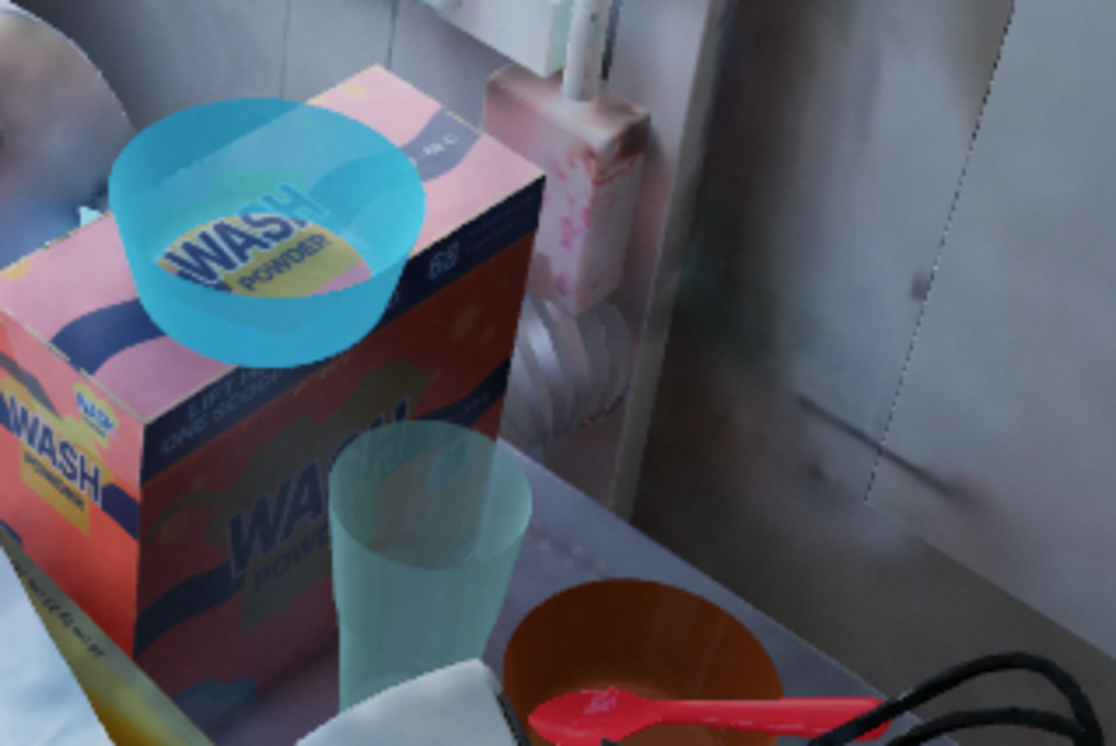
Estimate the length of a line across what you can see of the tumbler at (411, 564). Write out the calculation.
Actual size: about 7.4 cm
Edges: (333, 569), (517, 559)
Size in the image = sqrt((517 - 333)^2 + (569 - 559)^2) = 184 px
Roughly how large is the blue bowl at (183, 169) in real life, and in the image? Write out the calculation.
Actual size: about 11.4 cm
Edges: (118, 232), (418, 232)
Size in the image = 418 - 118 = 300 px
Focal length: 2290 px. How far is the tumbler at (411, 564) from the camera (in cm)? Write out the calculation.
Depth = focal length * actual size / size in the image = 2290 * 7.4 / 184 = 92.1 cm
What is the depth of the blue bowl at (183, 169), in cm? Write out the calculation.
Depth = focal length * actual size / size in the image = 2290 * 11.4 / 300 = 87.0 cm
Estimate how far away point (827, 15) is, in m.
1.091
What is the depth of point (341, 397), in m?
0.917
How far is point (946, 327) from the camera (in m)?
1.122
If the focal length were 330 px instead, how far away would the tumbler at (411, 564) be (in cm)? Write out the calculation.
Depth = focal length * actual size / size in the image = 330 * 7.4 / 184 = 13.3 cm
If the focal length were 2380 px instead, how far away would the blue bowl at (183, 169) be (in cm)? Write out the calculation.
Depth = focal length * actual size / size in the image = 2380 * 11.4 / 300 = 90.4 cm
